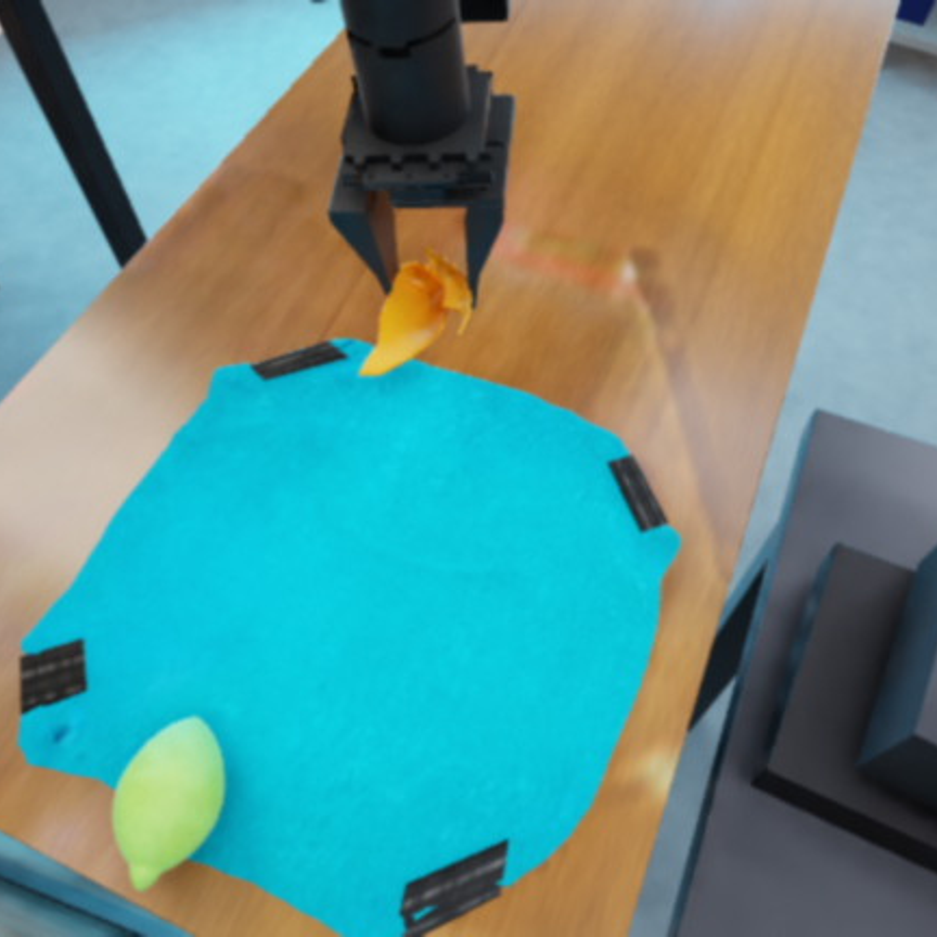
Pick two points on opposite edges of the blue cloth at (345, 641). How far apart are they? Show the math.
Real size ≈ 31.3 cm
Edge pixels: (230, 875), (476, 377)
Size in the image = √((476 − 230)² + (875 − 377)²) = 555 px
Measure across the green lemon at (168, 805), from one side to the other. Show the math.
Real size ≈ 4.8 cm
Edge pixels: (128, 764), (203, 840)
Size in the image = √((203 − 128)² + (840 − 764)²) = 107 px
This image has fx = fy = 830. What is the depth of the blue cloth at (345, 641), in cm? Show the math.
Depth = focal length × real size ÷ size in the image = 830 × 31.3 ÷ 555 = 46.8 cm
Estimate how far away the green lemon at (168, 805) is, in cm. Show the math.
Depth = focal length × real size ÷ size in the image = 830 × 4.8 ÷ 107 = 37.2 cm
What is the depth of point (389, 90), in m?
0.409
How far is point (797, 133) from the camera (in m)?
0.679
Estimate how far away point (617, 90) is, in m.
0.712
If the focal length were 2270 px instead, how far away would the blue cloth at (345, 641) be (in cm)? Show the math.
Depth = focal length × real size ÷ size in the image = 2270 × 31.3 ÷ 555 = 128.0 cm
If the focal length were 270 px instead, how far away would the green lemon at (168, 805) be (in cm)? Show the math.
Depth = focal length × real size ÷ size in the image = 270 × 4.8 ÷ 107 = 12.1 cm
